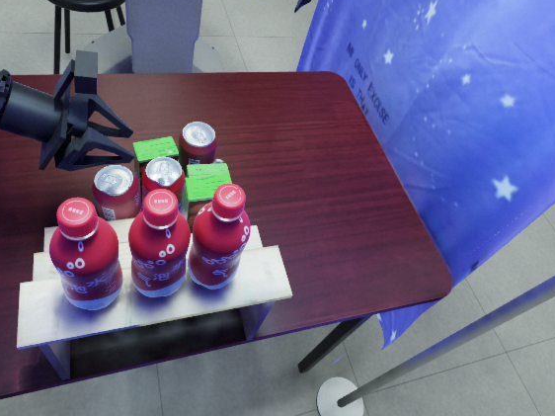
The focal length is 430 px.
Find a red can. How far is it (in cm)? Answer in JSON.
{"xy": [122, 205], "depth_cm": 64.1}
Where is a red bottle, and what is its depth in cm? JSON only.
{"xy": [150, 257], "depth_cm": 40.1}
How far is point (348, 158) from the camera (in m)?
0.932
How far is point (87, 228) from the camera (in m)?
0.356
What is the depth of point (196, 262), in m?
0.466
